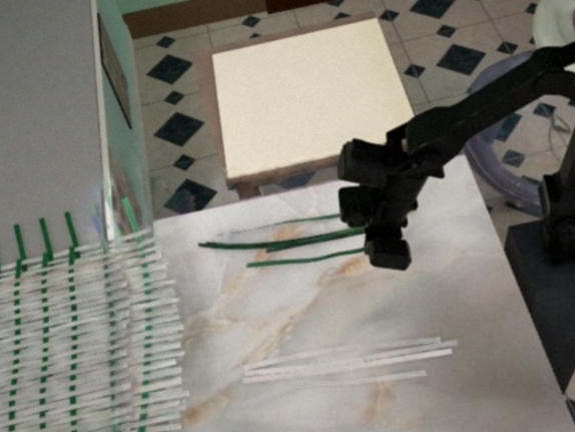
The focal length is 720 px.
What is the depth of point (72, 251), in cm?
120.3
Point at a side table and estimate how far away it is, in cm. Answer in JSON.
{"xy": [208, 90], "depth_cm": 164.0}
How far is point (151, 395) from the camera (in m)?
1.04
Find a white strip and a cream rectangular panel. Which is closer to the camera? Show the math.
White strip: pixel (298, 375), depth ≈ 115.3 cm
Cream rectangular panel: pixel (304, 88), depth ≈ 159.3 cm
Compare the depths: 115.3 < 159.3
Closer: white strip
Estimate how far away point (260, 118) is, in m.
1.56
